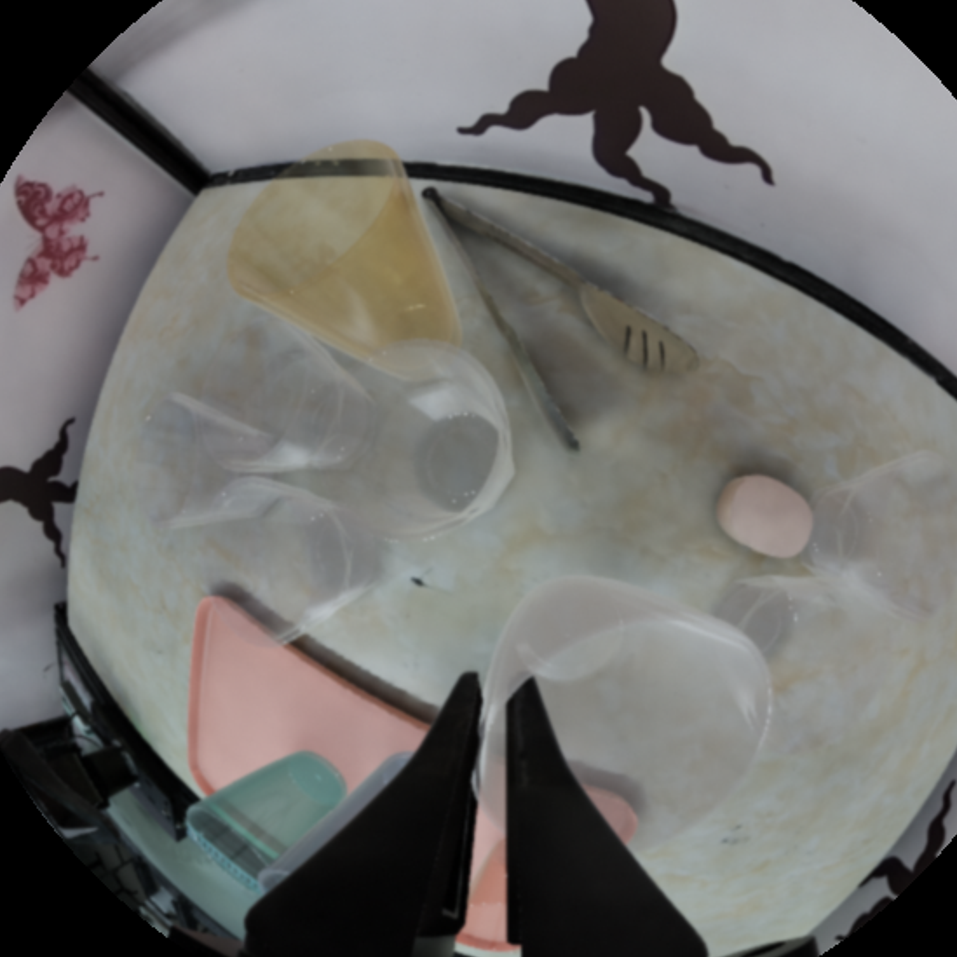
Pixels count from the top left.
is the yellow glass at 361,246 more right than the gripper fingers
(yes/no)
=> No.
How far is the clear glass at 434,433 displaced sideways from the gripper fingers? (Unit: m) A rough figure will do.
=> 0.04 to the left
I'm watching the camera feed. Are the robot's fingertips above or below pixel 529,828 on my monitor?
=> Above.
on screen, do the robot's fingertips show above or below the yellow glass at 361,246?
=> Below.
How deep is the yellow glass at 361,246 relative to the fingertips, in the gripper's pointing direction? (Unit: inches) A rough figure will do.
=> 3
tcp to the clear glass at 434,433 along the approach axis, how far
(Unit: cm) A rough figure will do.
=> 16
